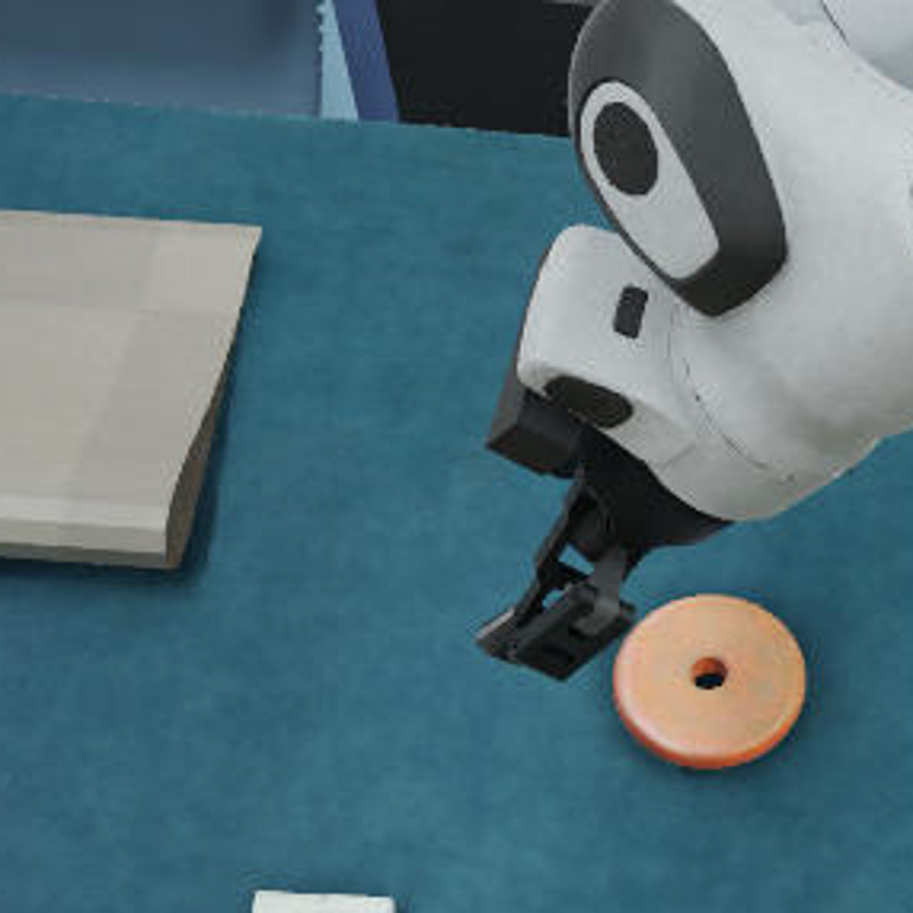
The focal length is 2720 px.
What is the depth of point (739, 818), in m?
1.23
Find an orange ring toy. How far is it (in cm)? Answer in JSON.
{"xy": [681, 713], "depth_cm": 123.6}
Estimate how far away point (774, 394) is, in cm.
94.8
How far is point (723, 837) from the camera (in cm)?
122.2
